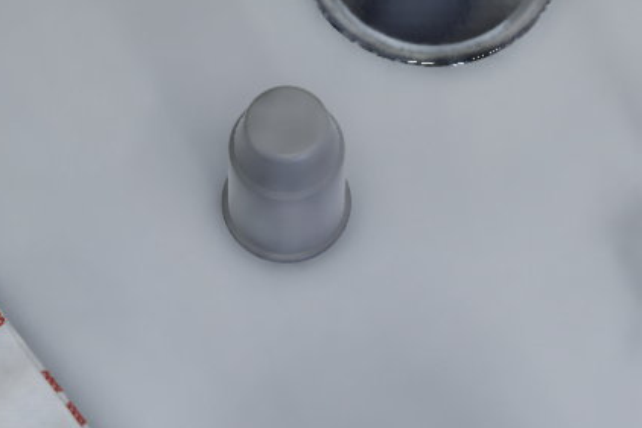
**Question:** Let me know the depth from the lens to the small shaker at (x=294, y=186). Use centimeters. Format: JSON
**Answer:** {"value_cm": 63.9}

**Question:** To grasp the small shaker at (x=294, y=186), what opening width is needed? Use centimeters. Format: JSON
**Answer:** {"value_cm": 4.0}

